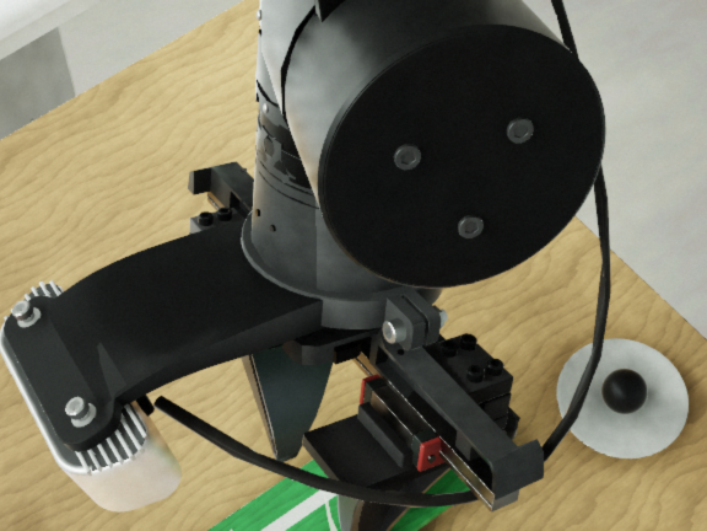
Relative to the camera, the point at x=519, y=196 sits at a depth of 229 millimeters.
The estimated depth of the marble at x=629, y=393 from the camera is 418 millimeters.
The point at x=446, y=155 has a depth from the camera of 219 millimeters.
From the lens, the point at x=5, y=311 is about 473 millimeters away.
